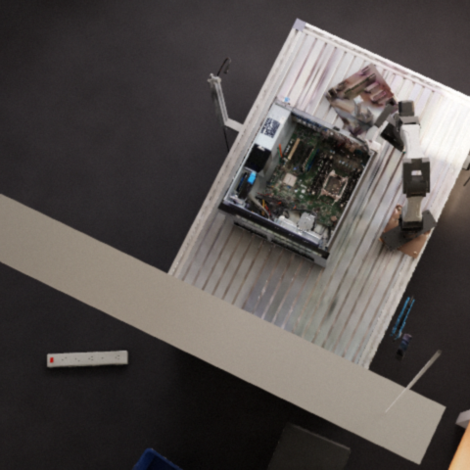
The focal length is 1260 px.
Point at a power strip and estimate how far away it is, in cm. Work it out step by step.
Pixel: (54, 359)
Opposite edges: (47, 360), (128, 357)
Size in the image = √((128 − 47)² + (360 − 357)²) = 81 px
True size ≈ 34.2 cm
Distance from the camera = focal length × true size ÷ size in the image = 1260 × 34.2 ÷ 81 = 532.0 cm
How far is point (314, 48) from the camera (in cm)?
473.8
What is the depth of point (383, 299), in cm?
455.5
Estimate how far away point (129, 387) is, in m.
5.317
